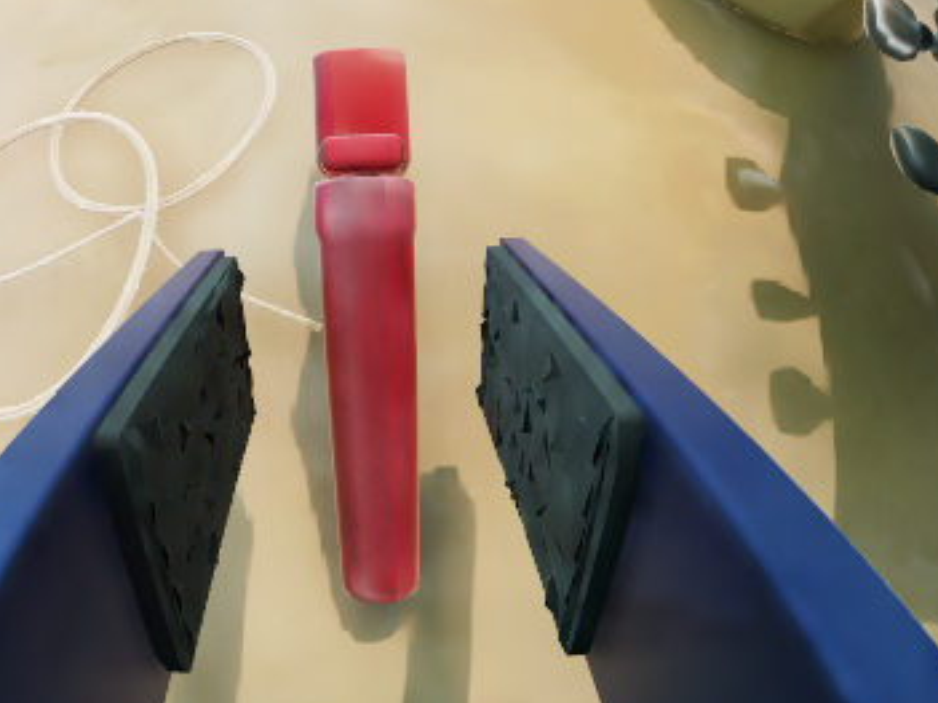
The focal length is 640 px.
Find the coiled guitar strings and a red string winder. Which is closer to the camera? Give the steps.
Coiled guitar strings: at (148, 215), depth ≈ 12.6 cm
Red string winder: at (386, 557), depth ≈ 9.9 cm
Depths: 9.9 < 12.6
Closer to the camera: red string winder
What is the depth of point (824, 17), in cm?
13.7
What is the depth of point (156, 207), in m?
0.127
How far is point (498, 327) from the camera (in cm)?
7.9
